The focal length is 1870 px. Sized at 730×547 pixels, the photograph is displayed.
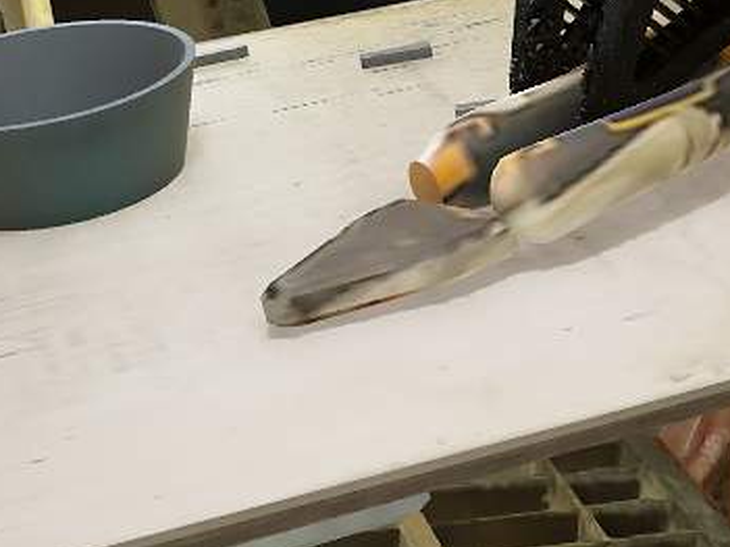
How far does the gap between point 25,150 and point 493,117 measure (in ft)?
0.411

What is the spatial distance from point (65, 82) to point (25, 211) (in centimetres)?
7.6

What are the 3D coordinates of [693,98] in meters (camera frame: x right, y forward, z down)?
(0.084, 0.478, -0.045)

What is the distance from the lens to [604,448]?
107.8cm

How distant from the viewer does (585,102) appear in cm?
48.4

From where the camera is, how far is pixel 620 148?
46.2 cm

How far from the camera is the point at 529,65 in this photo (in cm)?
50.6

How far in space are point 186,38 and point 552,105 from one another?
12.2 cm

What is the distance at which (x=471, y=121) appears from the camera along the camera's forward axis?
48.4cm

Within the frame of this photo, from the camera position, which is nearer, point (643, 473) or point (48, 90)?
point (48, 90)

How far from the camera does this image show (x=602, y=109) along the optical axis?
484 mm

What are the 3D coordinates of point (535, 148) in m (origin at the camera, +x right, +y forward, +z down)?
(0.042, 0.460, -0.031)

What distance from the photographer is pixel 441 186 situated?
47.7 centimetres

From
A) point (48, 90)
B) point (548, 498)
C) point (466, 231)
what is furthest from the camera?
point (548, 498)

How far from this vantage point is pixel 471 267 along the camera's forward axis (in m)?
0.451

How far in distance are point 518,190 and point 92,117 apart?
0.124 metres

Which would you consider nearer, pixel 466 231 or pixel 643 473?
pixel 466 231
